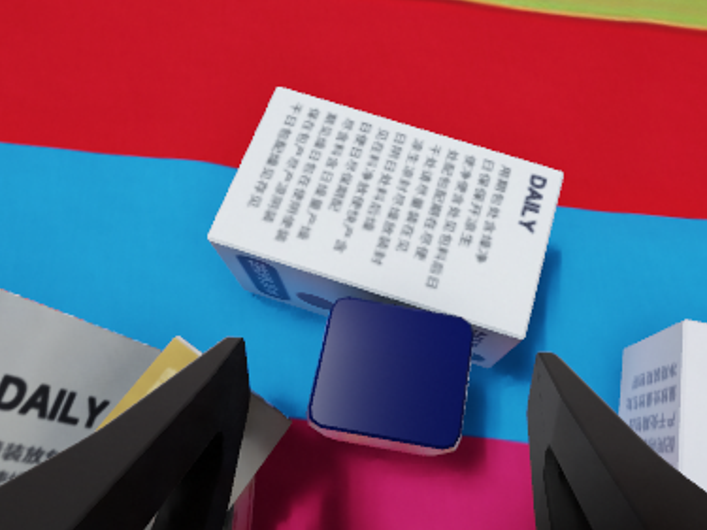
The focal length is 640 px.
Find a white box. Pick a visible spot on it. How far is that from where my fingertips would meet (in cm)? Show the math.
Where the fingertips would meet: pixel (389, 373), depth ~ 10.7 cm
White box: pixel (474, 225), depth ~ 13.5 cm
Forward = object depth - fingertip depth = 13.5 - 10.7 = 2.8 cm
Right of the fingertips ~ 1.7 cm
Down from the fingertips ~ -2.4 cm
Total distance = sqrt(forward**2 + right**2 + down**2) = sqrt(2.8**2 + 1.7**2 + (-2.4)**2) = 4.1 cm
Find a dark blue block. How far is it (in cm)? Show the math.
Location: (364, 397)
Edge pixels: (316, 363), (467, 390)
Size in the image = sqrt((467 - 316)**2 + (390 - 363)**2) = 153 px
Real size ~ 2.7 cm
Depth = focal length * real size / size in the image = 640 * 2.7 / 153 = 11.3 cm
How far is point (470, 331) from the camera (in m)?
0.12
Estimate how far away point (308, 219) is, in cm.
13.3
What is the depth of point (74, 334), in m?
0.11
